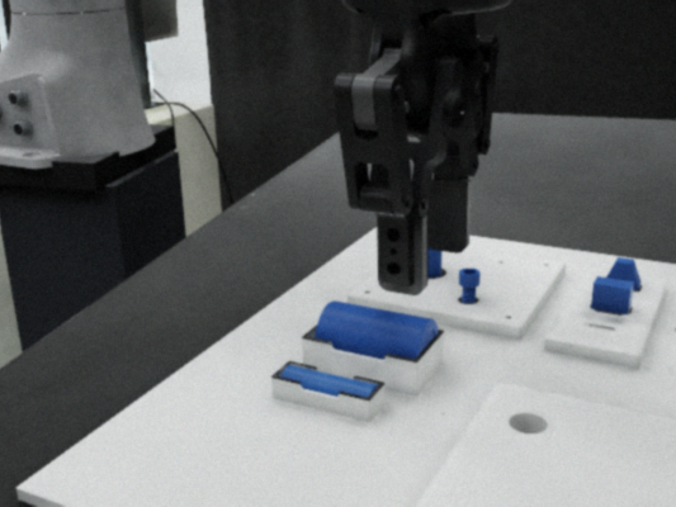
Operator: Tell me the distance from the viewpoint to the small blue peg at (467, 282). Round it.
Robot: 51 centimeters
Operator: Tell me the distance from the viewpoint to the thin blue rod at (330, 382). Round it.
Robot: 42 centimeters
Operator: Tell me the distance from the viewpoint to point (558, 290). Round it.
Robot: 55 centimeters
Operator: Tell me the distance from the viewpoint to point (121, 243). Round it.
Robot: 85 centimeters
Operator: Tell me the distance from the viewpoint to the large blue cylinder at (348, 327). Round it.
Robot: 44 centimeters
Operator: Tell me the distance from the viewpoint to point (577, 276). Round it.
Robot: 57 centimeters
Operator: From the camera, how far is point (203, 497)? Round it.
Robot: 36 centimeters
